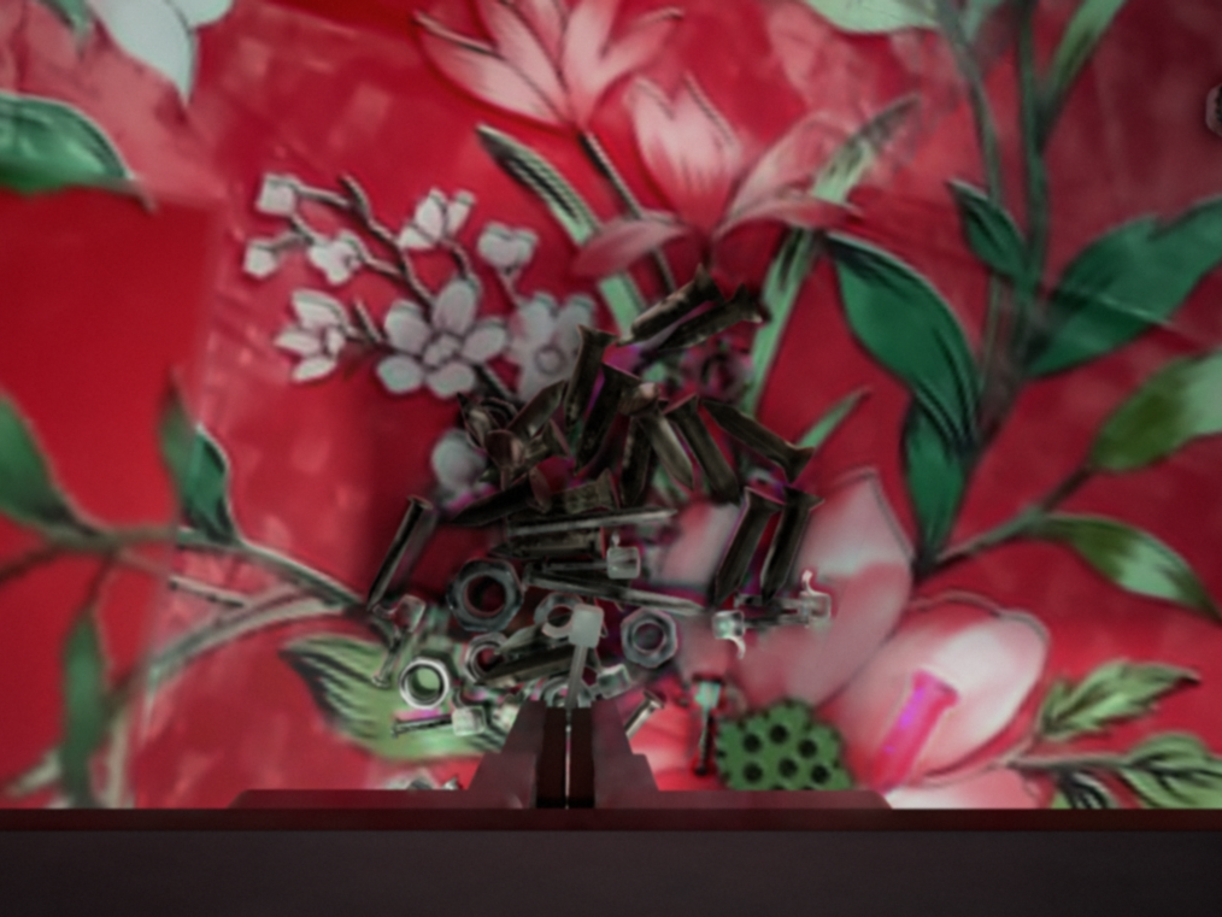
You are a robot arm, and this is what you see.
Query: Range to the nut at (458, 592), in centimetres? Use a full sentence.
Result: The nut at (458, 592) lies at roughly 22.8 centimetres from the camera.
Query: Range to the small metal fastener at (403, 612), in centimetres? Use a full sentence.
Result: The small metal fastener at (403, 612) lies at roughly 23.0 centimetres from the camera.
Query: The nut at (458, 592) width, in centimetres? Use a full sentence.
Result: The nut at (458, 592) has a width of 1.3 centimetres.
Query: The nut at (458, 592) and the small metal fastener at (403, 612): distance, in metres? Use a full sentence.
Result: The direct distance between the nut at (458, 592) and the small metal fastener at (403, 612) works out to 0.011 metres.
